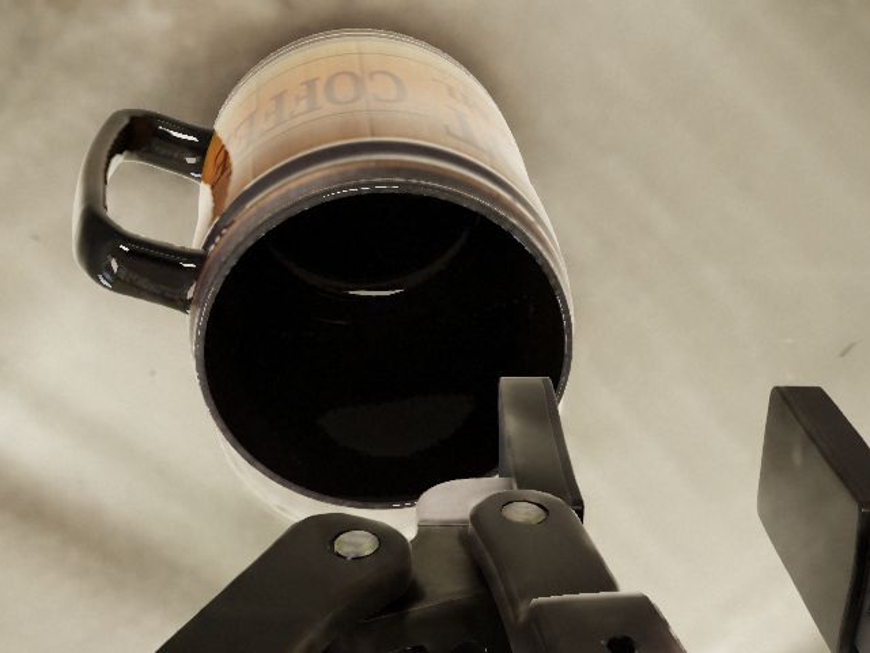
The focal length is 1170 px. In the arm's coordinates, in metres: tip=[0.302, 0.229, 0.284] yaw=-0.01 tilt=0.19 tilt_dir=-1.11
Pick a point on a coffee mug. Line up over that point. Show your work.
Coffee mug: pixel (386, 221)
Going straight down, the gripper lands at: (483, 55)
Offset right in the picture ≈ -0.029 m
Offset up in the picture ≈ -0.049 m
Picture right, in the arm's axes = (cos(yaw), sin(yaw)) = (cos(-0.01), sin(-0.01)) = (1.000, -0.010)
Picture up, in the arm's axes = (-sin(yaw), cos(yaw)) = (0.010, 1.000)
Move = offset right · picture right + offset up · picture up = -0.029 · (1.000, -0.010) + (-0.049) · (0.010, 1.000) = (-0.029, -0.049) m
New position = tip + move = (0.302, 0.229) + (-0.029, -0.049) = (0.273, 0.180) m
Length of the move = √((-0.029)² + (-0.049)²) = 0.057 m
Lined up to begin with (within 0.02 m)? 0.057 ≥ 0.02, so no
